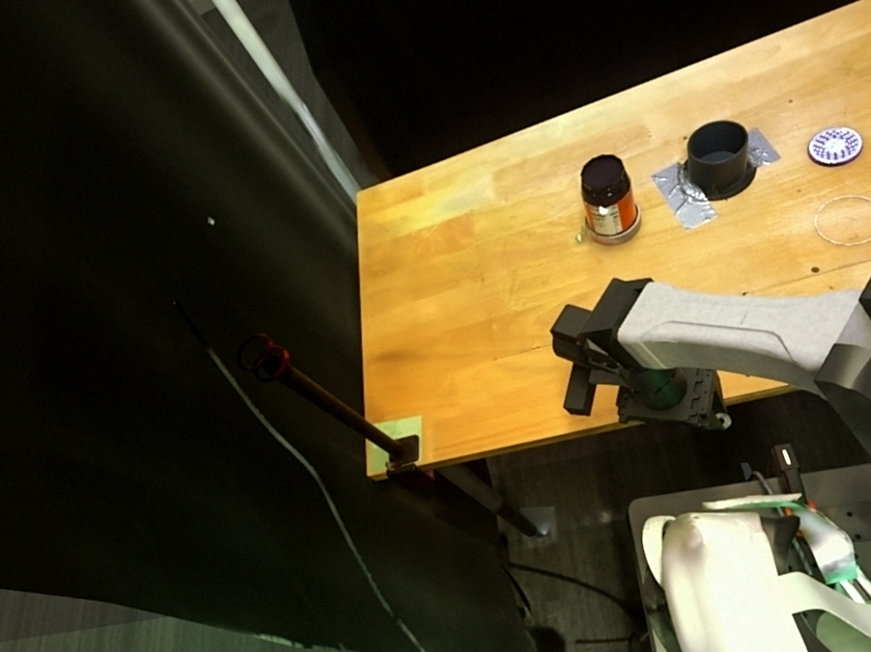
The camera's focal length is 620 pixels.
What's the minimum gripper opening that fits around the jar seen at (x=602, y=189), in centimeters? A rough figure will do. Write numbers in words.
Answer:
Seven centimetres
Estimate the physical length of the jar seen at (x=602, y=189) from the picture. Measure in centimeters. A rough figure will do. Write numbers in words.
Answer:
Twelve centimetres
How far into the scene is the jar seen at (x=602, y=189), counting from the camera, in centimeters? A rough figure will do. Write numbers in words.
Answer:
Eighty-seven centimetres
